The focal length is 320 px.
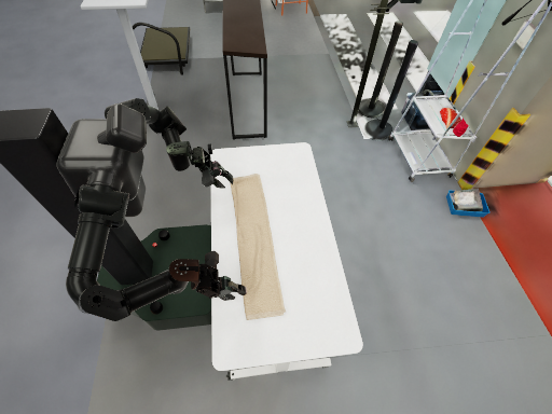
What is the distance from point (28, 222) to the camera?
247.8cm

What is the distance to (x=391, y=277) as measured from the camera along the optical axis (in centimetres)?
229.4

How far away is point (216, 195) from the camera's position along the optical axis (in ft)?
5.532

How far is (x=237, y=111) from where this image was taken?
3353mm

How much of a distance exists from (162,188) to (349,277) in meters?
1.699

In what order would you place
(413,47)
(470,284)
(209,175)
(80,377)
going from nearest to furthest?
(209,175) → (80,377) → (470,284) → (413,47)

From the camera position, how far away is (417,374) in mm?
1927

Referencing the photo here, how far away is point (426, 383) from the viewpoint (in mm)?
1901

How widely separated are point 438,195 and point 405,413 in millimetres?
1720

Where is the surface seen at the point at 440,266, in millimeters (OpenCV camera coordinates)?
(1217, 443, 2356)

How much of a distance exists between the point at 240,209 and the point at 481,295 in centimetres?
183.2

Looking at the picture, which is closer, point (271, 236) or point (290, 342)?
point (290, 342)

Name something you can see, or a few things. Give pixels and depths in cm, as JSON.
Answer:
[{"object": "blue bin", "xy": [460, 211], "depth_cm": 258.9}, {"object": "rack", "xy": [436, 124], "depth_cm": 258.8}, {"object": "long tan towel", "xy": [247, 191], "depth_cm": 170.0}, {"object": "post", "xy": [409, 56], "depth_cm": 260.8}]

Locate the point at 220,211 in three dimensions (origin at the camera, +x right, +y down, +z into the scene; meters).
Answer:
(-0.284, 0.025, 1.626)

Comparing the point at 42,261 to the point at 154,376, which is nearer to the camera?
the point at 154,376

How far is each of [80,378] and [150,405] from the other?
0.457 meters

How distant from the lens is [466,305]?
218.8 cm

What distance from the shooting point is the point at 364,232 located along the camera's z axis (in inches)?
98.99
